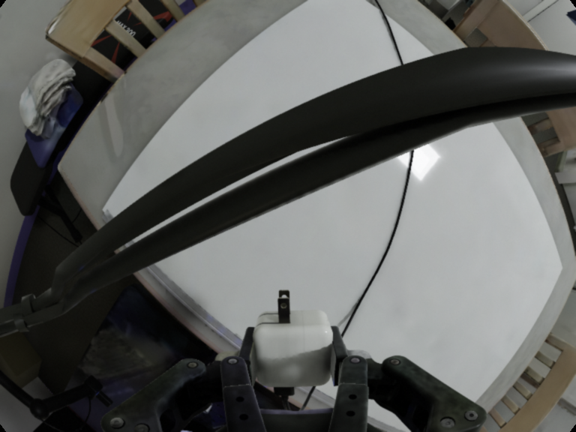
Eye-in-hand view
1. For this image, determine the depth of the white towel seen at (49, 88). I need it in millimetres. Digits only.
495
2. For this image, determine the depth of the chair seen at (97, 14). I need it in millimetres. Digits only.
233
3. For this image, determine the depth of the surface at (28, 125). I need it in millimetres. Digits only.
481
4. For this image, determine the depth of the surface at (325, 266). I need it in millimetres. Digits only.
330
5. For this image, determine the depth of the phone charger seen at (285, 357). I need it in millimetres. Digits only.
121
6. For this image, determine the depth of the surface at (403, 54). I need it in millimetres. Digits only.
323
7. Measure how far the chair seen at (97, 14) and the surface at (130, 90) are from each other. I need it in millimetres. Digits only.
185
8. How much distance separates the camera from the surface at (558, 244)? I need it in millimetres. Digits only.
356
